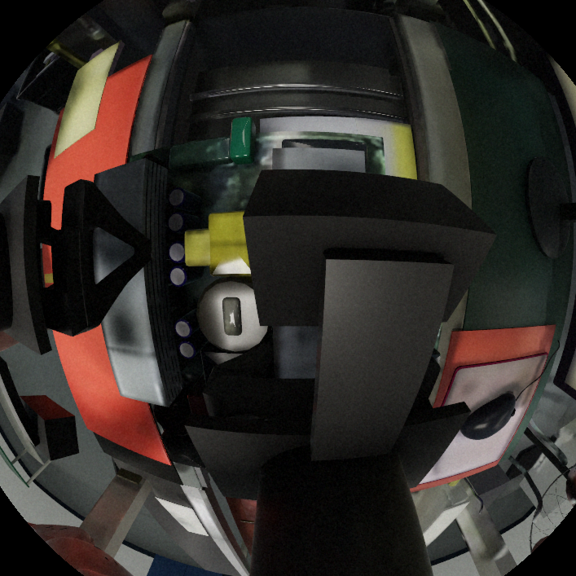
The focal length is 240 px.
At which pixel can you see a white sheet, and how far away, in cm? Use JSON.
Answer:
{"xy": [186, 520], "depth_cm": 41.0}

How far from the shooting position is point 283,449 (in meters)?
0.068

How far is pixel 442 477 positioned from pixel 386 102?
67.7cm

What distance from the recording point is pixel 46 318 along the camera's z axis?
6.9 cm

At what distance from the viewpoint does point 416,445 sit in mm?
68

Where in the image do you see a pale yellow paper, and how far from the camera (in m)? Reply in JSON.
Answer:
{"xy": [80, 127], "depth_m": 0.225}

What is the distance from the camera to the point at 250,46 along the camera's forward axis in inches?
12.37

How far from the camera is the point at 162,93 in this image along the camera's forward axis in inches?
8.64

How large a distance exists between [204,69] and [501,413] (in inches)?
34.41

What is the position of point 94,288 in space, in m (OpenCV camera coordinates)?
(-0.092, 0.000, 0.089)

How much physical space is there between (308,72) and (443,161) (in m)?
0.281

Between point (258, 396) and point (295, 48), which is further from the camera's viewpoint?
point (295, 48)

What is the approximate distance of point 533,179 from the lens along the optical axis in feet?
0.616

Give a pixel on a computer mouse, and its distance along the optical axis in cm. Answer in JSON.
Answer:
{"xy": [494, 415], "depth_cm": 22.6}

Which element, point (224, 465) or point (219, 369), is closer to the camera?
point (224, 465)

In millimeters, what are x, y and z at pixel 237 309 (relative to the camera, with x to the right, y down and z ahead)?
(-35, 15, 163)

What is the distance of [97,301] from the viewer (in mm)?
86

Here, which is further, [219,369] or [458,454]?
[458,454]

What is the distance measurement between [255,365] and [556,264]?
46.8cm

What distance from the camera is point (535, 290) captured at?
0.740 feet
